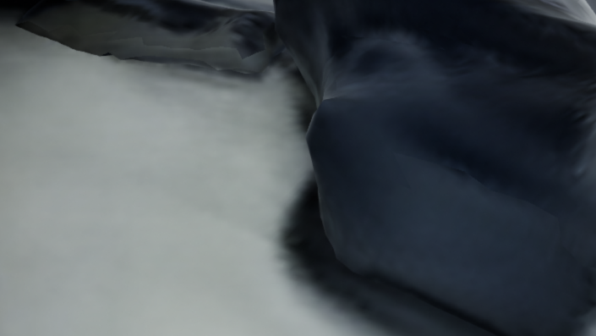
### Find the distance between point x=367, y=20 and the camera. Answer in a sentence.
It's roughly 297 mm from the lens.

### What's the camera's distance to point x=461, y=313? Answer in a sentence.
Point x=461, y=313 sits about 243 mm away.

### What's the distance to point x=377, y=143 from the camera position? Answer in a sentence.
Point x=377, y=143 sits about 256 mm away.

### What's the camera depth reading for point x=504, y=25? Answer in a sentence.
It's roughly 275 mm from the lens.

